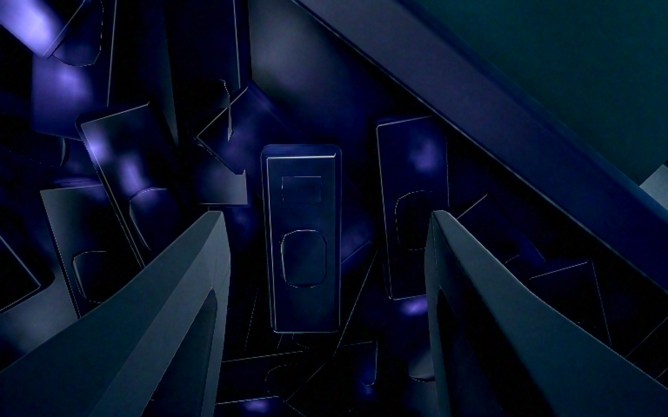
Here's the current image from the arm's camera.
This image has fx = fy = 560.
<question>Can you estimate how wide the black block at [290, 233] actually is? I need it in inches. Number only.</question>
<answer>0.6</answer>
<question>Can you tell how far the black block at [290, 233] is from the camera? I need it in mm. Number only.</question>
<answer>116</answer>
